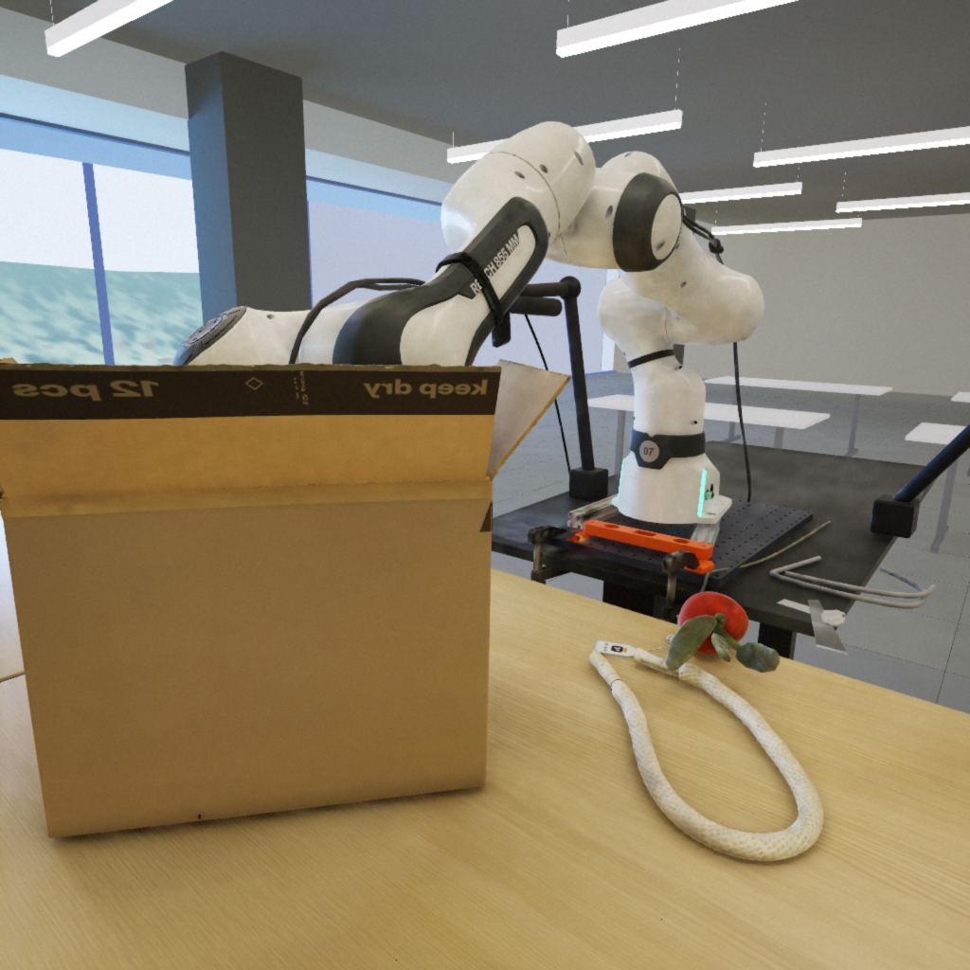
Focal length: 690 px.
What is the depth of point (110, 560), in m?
0.478
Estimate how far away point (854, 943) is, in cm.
44.1
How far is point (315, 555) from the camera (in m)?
0.506
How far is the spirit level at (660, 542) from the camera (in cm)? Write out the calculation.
True size ≈ 20.2 cm
Edges: (583, 526), (712, 553)
Apparent size = √((712 − 583)² + (553 − 526)²) = 132 px
Depth = focal length × true size / apparent size = 690 × 20.2 / 132 = 105.6 cm
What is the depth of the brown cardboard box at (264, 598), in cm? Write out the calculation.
True size ≈ 33.3 cm
Edges: (14, 597), (490, 599)
Apparent size = √((490 − 14)² + (599 − 597)²) = 476 px
Depth = focal length × true size / apparent size = 690 × 33.3 / 476 = 48.3 cm
